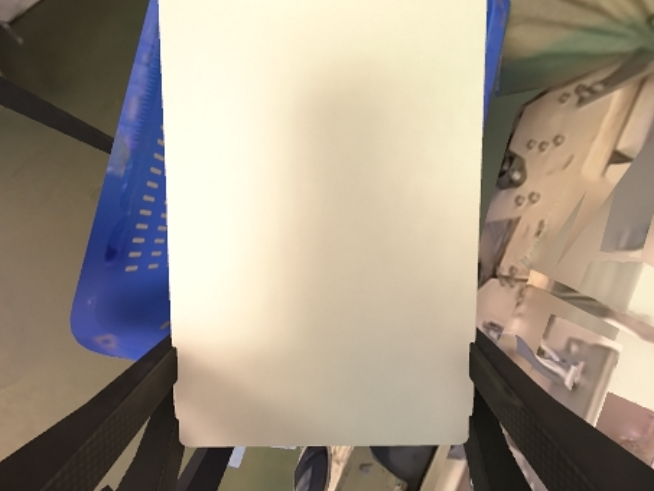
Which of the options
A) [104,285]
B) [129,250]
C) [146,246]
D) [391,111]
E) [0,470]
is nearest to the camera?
[0,470]

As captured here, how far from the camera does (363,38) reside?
79 millimetres

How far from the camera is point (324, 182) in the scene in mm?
83

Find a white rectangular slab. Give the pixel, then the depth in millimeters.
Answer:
(299, 312), 86 millimeters

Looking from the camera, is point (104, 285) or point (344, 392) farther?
point (104, 285)

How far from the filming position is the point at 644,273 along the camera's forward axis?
0.32m

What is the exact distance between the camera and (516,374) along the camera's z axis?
0.07m

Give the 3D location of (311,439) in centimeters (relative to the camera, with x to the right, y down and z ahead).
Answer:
(-0.4, 5.5, 8.9)

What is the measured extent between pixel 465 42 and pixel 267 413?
11.2 centimetres

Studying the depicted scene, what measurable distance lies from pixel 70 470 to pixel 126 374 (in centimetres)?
2.4

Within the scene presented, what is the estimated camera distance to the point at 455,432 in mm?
88

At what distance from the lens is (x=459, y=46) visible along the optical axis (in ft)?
0.26

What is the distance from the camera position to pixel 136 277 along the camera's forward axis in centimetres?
52.6

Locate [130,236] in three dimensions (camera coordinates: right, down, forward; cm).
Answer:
(-30.2, -1.5, 48.9)

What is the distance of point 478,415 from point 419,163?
0.235 ft

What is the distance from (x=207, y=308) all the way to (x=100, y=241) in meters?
0.45

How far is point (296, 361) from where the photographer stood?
0.286 ft

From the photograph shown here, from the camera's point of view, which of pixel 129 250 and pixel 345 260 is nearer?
pixel 345 260
